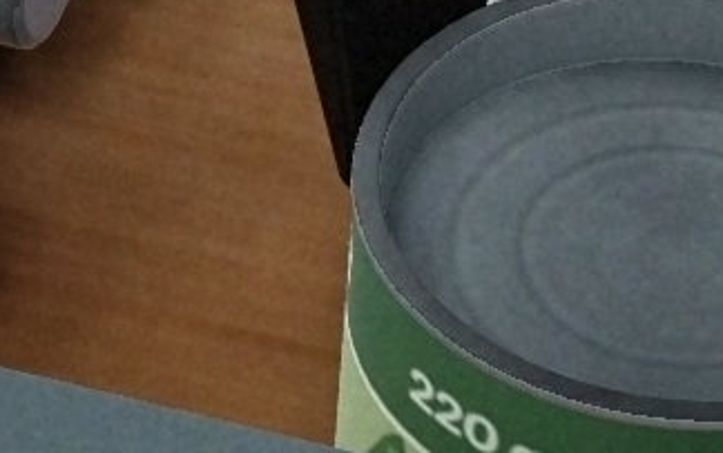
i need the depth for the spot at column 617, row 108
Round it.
Its depth is about 57 centimeters.
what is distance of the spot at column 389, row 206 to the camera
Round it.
It's about 56 centimeters away.
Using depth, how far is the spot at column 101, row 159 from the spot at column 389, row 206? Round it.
Somewhere around 8 centimeters.
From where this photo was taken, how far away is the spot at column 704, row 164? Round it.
56 centimeters or so.
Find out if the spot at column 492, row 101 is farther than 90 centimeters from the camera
no
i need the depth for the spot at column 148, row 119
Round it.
I'd say 63 centimeters.
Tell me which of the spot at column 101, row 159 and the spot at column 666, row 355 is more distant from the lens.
I think the spot at column 101, row 159.
